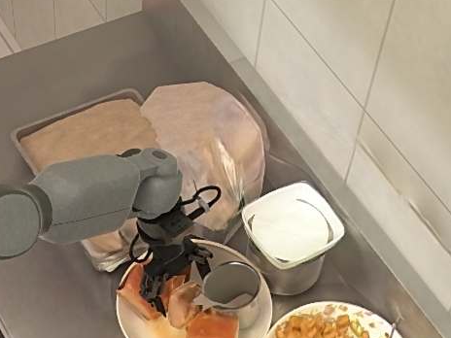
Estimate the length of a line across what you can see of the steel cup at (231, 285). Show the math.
True size ≈ 10.8 cm
Opposite edges: (211, 269), (260, 310)
Apparent size = √((260 − 211)² + (310 − 269)²) = 64 px
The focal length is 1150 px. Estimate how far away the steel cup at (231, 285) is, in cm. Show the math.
Depth = focal length × true size ÷ apparent size = 1150 × 10.8 ÷ 64 = 194.1 cm
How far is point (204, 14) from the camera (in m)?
2.188
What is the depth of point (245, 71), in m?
2.109
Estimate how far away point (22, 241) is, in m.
1.395
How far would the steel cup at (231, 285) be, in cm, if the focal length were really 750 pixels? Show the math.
Depth = focal length × true size ÷ apparent size = 750 × 10.8 ÷ 64 = 126.6 cm
